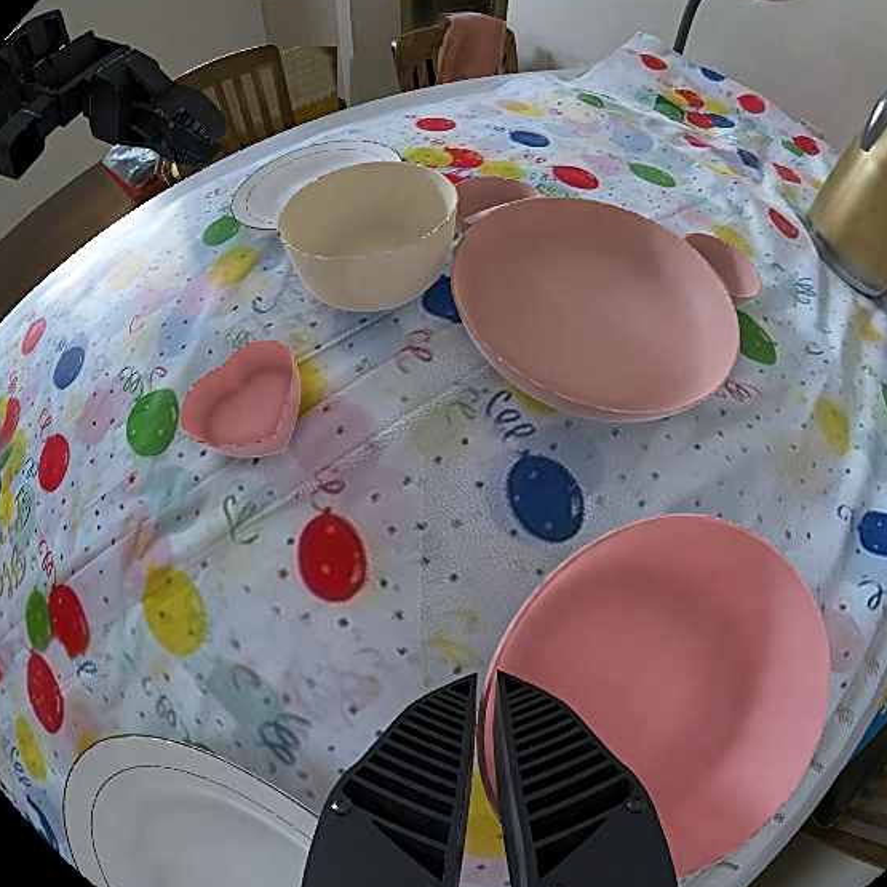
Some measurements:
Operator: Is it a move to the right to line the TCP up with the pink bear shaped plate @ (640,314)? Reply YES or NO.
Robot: YES
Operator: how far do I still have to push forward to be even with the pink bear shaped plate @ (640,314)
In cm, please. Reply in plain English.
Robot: The fingertips would draw even with the pink bear shaped plate @ (640,314) after a forward move of 18.5cm.
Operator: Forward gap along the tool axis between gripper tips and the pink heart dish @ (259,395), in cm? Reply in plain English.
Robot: Ignoring sideways offset, the pink heart dish @ (259,395) is ahead of the fingertips along the gripper's pointing direction by 13.7cm.
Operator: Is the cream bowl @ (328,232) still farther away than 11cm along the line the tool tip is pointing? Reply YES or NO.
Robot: YES
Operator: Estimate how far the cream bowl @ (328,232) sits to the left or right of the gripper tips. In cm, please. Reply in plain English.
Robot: Compared with the fingertips, the cream bowl @ (328,232) sits off to the side by 10.8cm left.
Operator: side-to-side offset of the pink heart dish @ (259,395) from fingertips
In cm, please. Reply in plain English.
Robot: The left/right gap between the gripper fingers and the pink heart dish @ (259,395) measures 12.5cm left.
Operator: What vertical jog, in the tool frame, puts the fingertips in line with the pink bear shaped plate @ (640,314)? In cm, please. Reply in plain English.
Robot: The up/down offset of the pink bear shaped plate @ (640,314) from the tool axis, in the gripper's frame, is 11.4cm up.
